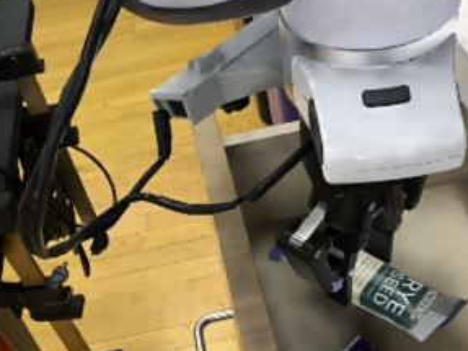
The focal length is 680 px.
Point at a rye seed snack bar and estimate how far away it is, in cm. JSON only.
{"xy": [432, 309], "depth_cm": 47.0}
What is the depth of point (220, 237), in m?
0.43
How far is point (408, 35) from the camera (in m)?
0.31
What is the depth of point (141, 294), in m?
1.48
